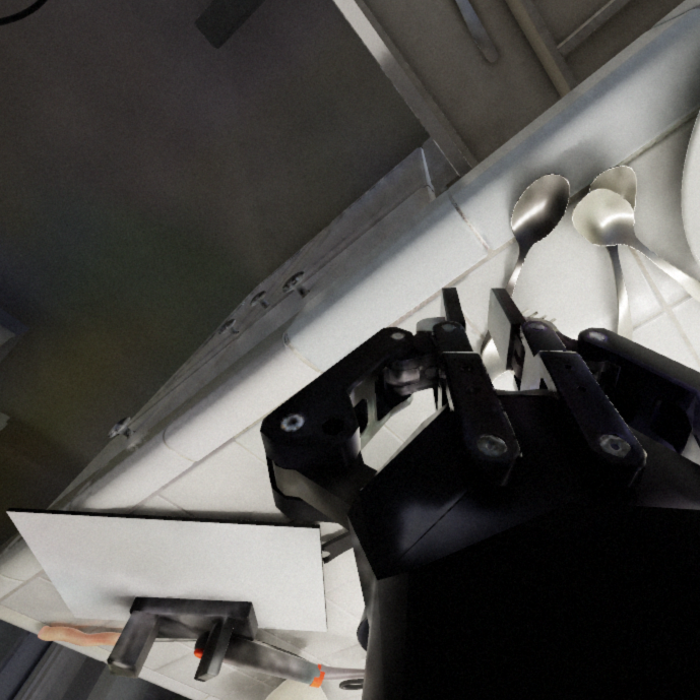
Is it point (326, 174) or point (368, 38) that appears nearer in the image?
point (368, 38)

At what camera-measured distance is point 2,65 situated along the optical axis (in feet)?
3.385

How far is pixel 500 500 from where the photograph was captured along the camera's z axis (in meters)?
0.074

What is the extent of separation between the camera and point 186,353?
155.1cm

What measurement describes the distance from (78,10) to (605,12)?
51.74 inches

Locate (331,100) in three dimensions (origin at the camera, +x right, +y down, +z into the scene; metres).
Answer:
(-0.051, -0.721, 0.922)

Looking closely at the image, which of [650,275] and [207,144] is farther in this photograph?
[207,144]

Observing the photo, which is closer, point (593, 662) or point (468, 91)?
point (593, 662)

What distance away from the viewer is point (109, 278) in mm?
1401

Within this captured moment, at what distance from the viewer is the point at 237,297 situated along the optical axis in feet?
4.472

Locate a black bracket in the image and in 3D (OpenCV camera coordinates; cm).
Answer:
(161,623), at (-19.4, 28.2, 49.6)

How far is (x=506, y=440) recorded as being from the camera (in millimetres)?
76

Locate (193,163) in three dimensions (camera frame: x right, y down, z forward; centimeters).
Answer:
(-47.1, -59.4, 110.0)

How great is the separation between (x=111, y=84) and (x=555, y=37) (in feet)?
4.066

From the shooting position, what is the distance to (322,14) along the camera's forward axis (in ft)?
2.645

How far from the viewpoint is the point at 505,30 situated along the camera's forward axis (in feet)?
0.849

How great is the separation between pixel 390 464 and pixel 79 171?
150.6 cm

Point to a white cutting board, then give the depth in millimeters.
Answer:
(195,553), 433 millimeters

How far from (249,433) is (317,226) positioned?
95.0 centimetres
